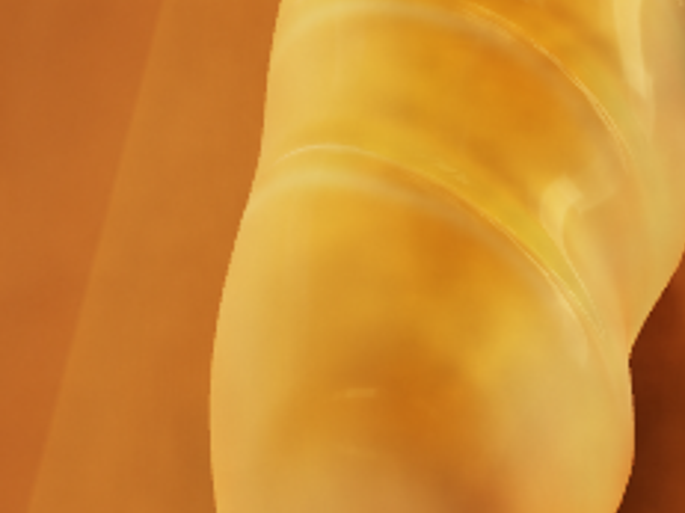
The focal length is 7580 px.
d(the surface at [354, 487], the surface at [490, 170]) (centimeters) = 3.2
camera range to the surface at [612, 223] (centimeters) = 56.1
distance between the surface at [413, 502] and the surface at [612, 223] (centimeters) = 3.8
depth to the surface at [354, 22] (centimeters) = 57.0
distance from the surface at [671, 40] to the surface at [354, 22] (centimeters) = 2.6
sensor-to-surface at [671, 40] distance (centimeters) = 57.8
